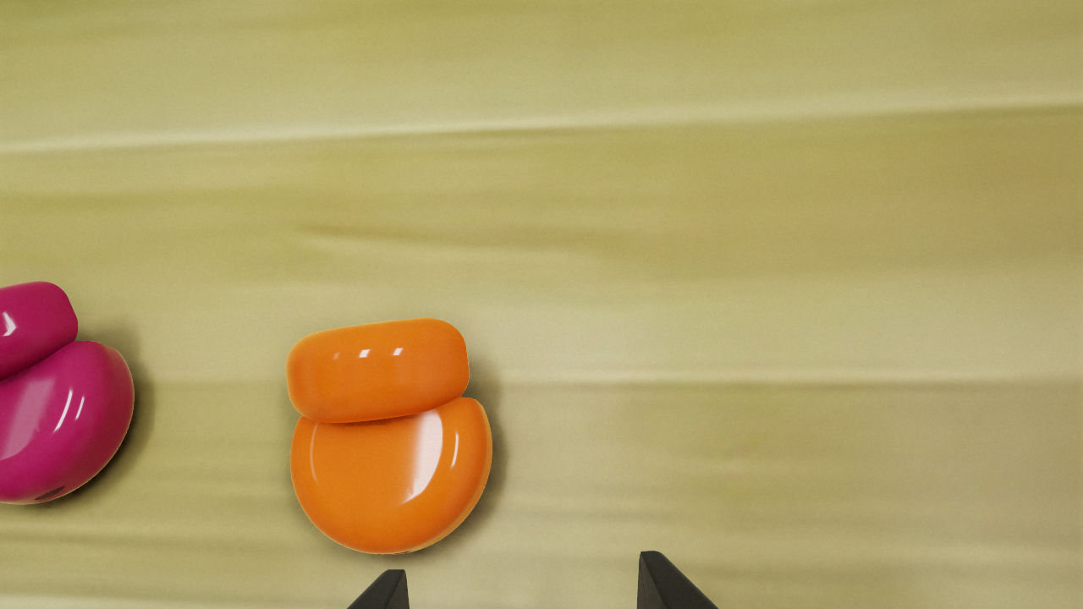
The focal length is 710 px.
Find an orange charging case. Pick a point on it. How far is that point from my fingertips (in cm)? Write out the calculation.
Where the fingertips would meet: pixel (523, 595), depth ≈ 10.8 cm
Orange charging case: pixel (370, 393), depth ≈ 15.9 cm
Forward = object depth - fingertip depth = 15.9 - 10.8 = 5.1 cm
Right of the fingertips ≈ -3.5 cm
Down from the fingertips ≈ -2.4 cm
Distance = √(forward² + right² + down²) = √(5.1² + (-3.5)² + (-2.4)²) = 6.6 cm
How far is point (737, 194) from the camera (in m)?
0.207
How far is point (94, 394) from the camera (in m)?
0.187
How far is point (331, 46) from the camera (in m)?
0.248
